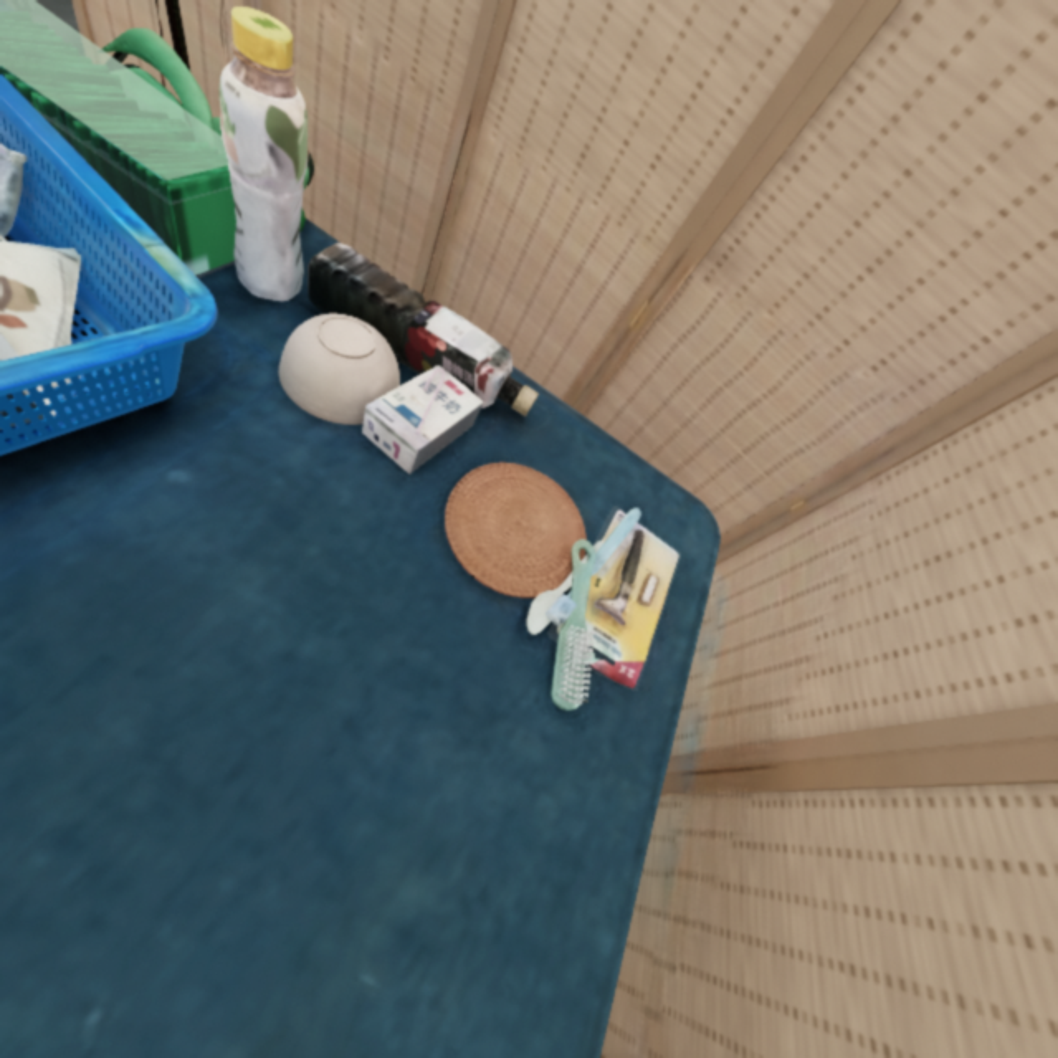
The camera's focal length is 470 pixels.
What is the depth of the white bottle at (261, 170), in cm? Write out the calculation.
Real span ≈ 6.3 cm
Edges: (229, 172), (305, 169)
Span in pixels = √((305 − 229)² + (172 − 169)²) = 76 px
Distance = focal length × real span ÷ span in pixels = 470 × 6.3 ÷ 76 = 39.0 cm
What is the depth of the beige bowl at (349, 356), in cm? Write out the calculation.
Real span ≈ 10.5 cm
Edges: (301, 406), (375, 329)
Span in pixels = √((375 − 301)² + (406 − 329)²) = 107 px
Distance = focal length × real span ÷ span in pixels = 470 × 10.5 ÷ 107 = 46.1 cm
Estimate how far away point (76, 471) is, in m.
0.348
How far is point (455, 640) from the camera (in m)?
0.404
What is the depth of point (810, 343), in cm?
81.3
